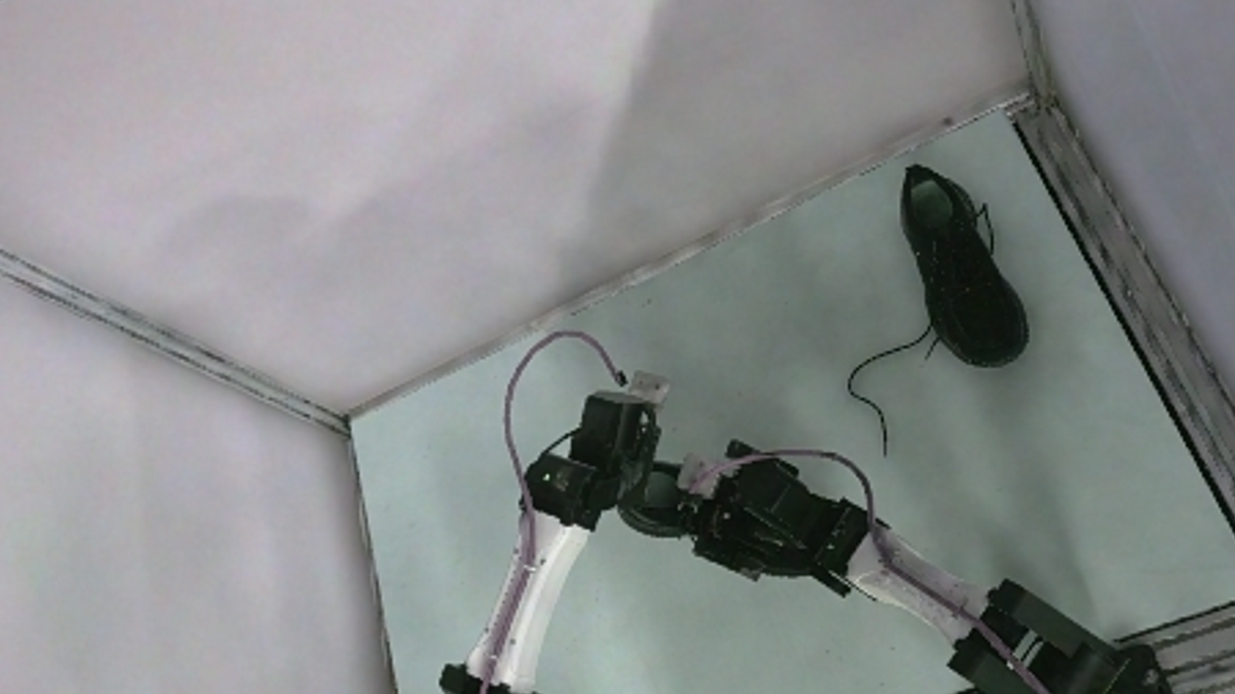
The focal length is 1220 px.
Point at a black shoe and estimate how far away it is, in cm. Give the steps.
Position in the image: (961, 292)
Edge pixels: (905, 171), (1002, 364)
Span in the image = √((1002 − 905)² + (364 − 171)²) = 216 px
Physical span ≈ 27.5 cm
Depth = focal length × physical span ÷ span in the image = 1220 × 27.5 ÷ 216 = 155.3 cm
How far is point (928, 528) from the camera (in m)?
1.520
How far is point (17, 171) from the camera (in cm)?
136.3
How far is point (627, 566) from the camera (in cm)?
169.3
